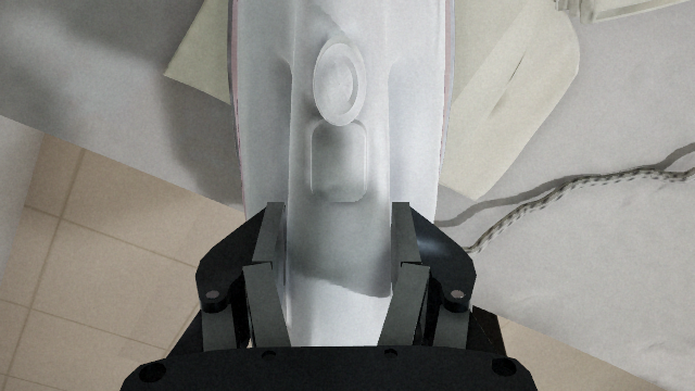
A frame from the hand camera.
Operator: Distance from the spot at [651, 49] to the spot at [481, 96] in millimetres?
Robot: 82 millimetres.
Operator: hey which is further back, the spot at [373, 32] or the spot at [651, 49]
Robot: The spot at [651, 49].
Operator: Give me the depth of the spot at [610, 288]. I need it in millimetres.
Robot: 380 millimetres.
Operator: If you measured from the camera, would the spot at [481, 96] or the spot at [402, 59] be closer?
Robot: The spot at [402, 59].
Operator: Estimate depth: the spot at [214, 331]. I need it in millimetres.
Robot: 142 millimetres.
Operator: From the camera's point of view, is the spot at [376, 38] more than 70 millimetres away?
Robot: Yes.
